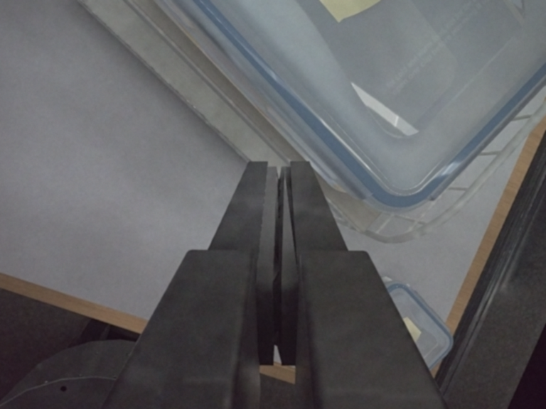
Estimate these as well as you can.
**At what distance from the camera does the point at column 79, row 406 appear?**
The z-distance from the camera to the point at column 79, row 406 is 25.4 inches.

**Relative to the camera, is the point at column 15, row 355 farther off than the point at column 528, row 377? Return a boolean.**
False

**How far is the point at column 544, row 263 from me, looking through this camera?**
The depth of the point at column 544, row 263 is 45.8 inches.

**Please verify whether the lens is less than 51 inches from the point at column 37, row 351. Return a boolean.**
True

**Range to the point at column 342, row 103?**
Relative to the camera, the point at column 342, row 103 sits at a depth of 4.7 inches.

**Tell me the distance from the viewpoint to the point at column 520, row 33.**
Measured from the camera, the point at column 520, row 33 is 5.0 inches away.

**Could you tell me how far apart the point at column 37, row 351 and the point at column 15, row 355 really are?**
The direct distance between the point at column 37, row 351 and the point at column 15, row 355 works out to 2.4 inches.

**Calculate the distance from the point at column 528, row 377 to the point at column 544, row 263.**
The point at column 528, row 377 and the point at column 544, row 263 are 16.7 inches apart.

